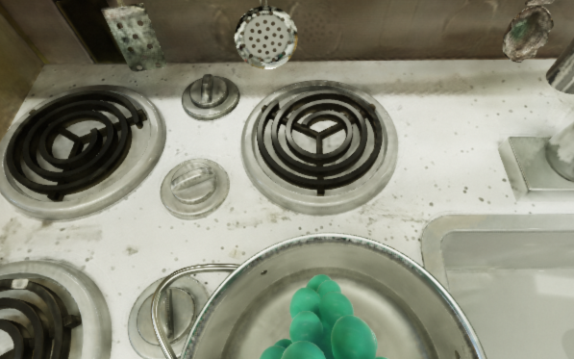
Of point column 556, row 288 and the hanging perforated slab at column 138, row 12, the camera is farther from point column 556, row 288.
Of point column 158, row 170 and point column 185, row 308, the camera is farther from point column 158, row 170.
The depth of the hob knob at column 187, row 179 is 259 millimetres.
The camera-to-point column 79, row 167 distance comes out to 274 millimetres.
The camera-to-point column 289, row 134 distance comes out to 279 millimetres.
